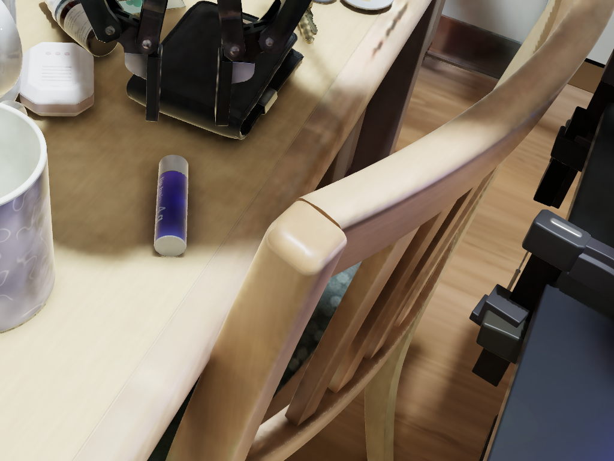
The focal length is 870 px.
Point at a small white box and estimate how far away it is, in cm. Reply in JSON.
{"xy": [69, 92], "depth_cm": 54.7}
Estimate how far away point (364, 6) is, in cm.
69.2
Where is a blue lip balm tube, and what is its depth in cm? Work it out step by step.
Position in the image: (171, 227)
Edges: (156, 216), (187, 217)
Size in the image = √((187 - 156)² + (217 - 216)²) = 31 px
Actual size ≈ 1.8 cm
Distance = focal length × actual size / size in the image = 870 × 1.8 / 31 = 50.5 cm
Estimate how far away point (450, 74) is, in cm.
200.1
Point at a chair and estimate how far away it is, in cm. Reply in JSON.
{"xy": [349, 313], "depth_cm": 55.6}
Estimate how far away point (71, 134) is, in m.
0.551
